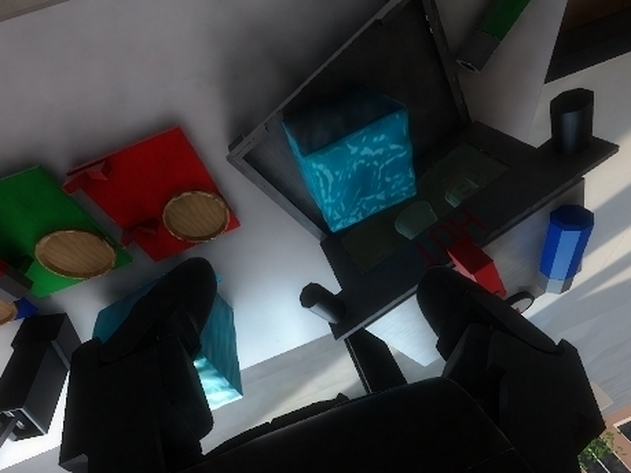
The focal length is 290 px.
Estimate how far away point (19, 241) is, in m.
0.205
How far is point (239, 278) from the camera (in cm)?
29.8
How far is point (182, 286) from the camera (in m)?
0.107
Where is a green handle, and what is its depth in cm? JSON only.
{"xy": [480, 43], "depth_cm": 20.3}
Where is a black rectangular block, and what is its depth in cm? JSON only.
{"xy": [36, 351], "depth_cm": 23.1}
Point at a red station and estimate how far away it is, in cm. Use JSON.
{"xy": [136, 194], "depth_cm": 20.9}
